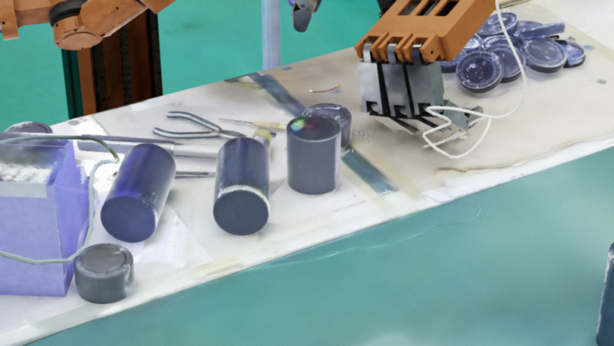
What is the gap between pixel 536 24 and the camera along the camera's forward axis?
6.269ft

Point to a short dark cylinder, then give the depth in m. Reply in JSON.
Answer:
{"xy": [107, 285], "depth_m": 1.347}

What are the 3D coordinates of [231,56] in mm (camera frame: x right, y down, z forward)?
(-204, -312, 3461)

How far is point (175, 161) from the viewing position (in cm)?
160.4

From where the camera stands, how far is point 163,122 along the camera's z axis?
1.685 meters

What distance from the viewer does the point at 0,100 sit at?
3.254 m

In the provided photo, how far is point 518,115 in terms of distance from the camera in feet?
5.589

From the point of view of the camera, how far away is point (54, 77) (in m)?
3.358

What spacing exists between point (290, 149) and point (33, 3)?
1.260ft

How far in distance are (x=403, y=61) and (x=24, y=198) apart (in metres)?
0.491

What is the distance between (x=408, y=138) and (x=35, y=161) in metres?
0.520

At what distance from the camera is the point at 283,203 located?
1525 millimetres

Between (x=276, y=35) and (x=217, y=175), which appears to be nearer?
(x=217, y=175)

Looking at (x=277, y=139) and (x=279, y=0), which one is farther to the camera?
(x=279, y=0)

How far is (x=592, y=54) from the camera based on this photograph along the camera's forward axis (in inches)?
73.00

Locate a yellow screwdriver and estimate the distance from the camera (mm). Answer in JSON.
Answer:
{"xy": [258, 124], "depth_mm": 1671}

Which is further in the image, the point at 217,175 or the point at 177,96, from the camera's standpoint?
the point at 177,96

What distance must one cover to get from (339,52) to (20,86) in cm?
165.9

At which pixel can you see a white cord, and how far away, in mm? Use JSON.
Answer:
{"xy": [456, 133], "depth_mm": 1589}

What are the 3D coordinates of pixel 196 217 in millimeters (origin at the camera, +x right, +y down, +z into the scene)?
(-129, 52, 1499)
